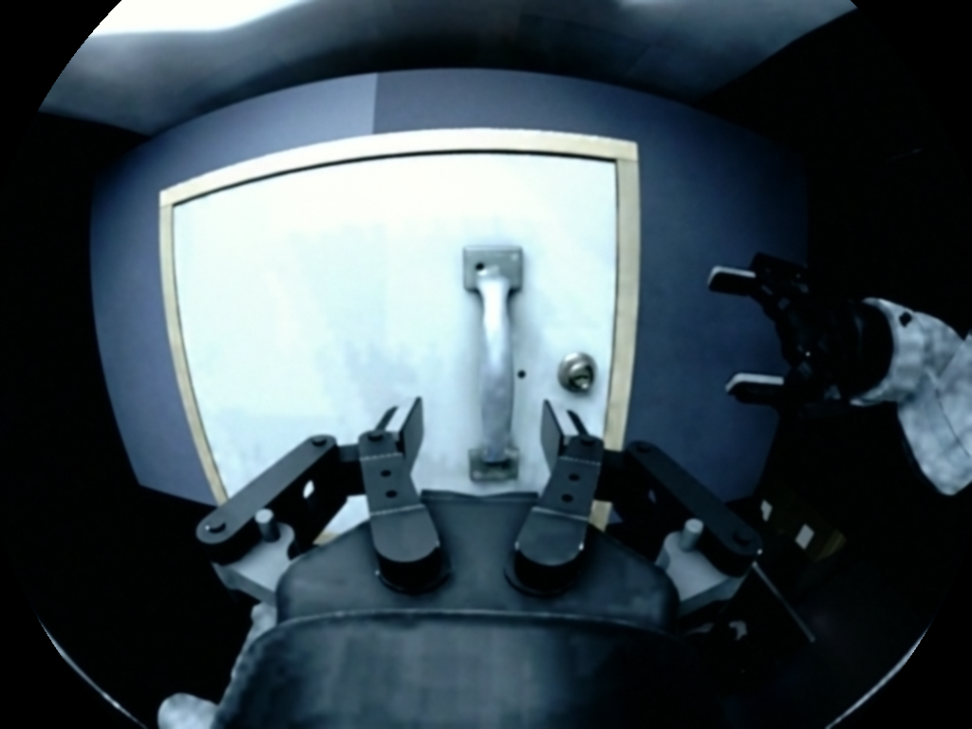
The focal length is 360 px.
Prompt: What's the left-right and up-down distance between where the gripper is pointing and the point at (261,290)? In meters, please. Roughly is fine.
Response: You'd go 0.13 metres left and 0.06 metres up.

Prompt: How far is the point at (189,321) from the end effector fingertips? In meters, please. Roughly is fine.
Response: Looks like 0.20 metres.

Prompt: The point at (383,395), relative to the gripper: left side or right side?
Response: left

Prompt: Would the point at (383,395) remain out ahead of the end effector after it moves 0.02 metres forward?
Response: Yes.

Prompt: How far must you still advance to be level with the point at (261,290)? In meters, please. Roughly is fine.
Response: Roughly 0.03 metres ahead of the tips.

